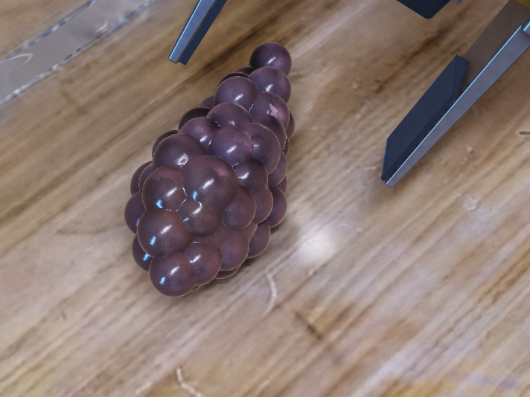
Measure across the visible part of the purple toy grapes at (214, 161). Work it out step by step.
Real size ≈ 6.1 cm
Edges: (178, 123), (274, 226)
Size in the image = sqrt((274 - 178)^2 + (226 - 123)^2) = 141 px
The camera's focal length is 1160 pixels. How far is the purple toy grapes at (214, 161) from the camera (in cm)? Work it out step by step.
Distance from the camera = focal length * real size / size in the image = 1160 * 6.1 / 141 = 50.2 cm
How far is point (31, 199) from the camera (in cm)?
52.7
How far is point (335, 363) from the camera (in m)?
0.507
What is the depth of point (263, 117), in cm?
49.7
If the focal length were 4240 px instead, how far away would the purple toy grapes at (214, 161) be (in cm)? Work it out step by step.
Distance from the camera = focal length * real size / size in the image = 4240 * 6.1 / 141 = 183.4 cm
